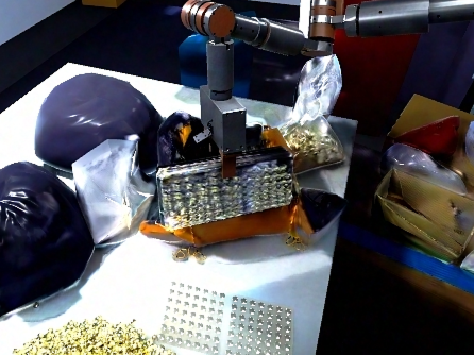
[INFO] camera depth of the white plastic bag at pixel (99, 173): 42.5 inches.
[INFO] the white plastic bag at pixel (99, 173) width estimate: 8.0 inches.
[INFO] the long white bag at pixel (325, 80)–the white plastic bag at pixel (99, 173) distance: 31.0 inches.
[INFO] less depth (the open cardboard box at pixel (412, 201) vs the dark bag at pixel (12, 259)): The dark bag.
